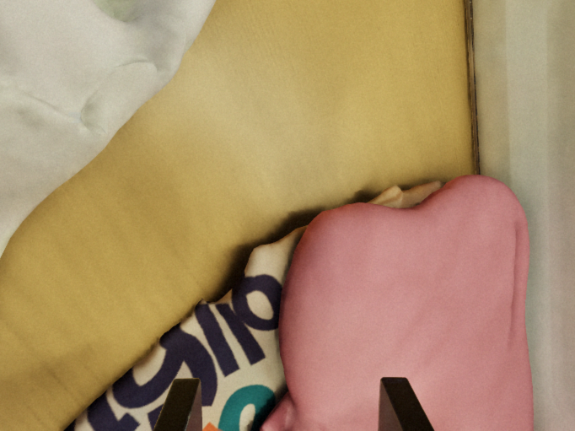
Prompt: Measured only along the gripper's pointing direction, how far away from the fingertips is point (401, 84)?
[1] 0.136 m
[2] 0.064 m
Response: [1] 0.136 m

Prompt: how to center the jaws on point (401, 84)? left or right, up or down, how much
[1] left 0.065 m, down 0.096 m
[2] left 0.065 m, up 0.096 m
[3] right 0.065 m, down 0.096 m
[4] right 0.065 m, up 0.096 m
Response: [4] right 0.065 m, up 0.096 m

Prompt: Q: lateral offset of point (491, 265) from the end effector's fingertips.
[1] left 0.111 m
[2] right 0.111 m
Response: [2] right 0.111 m

Prompt: If I wanted my jaws lined up with point (212, 353), how far would I slide sideways?
[1] left 0.031 m
[2] right 0.031 m
Response: [1] left 0.031 m

Prompt: Would point (212, 353) remain out ahead of the end effector after it moves 0.1 m forward?
[1] No
[2] Yes
Response: [1] No

Prompt: Looking down the gripper's axis, how far ahead of the tips is point (491, 265)?
[1] 0.036 m
[2] 0.077 m
[3] 0.113 m
[4] 0.053 m
Response: [3] 0.113 m

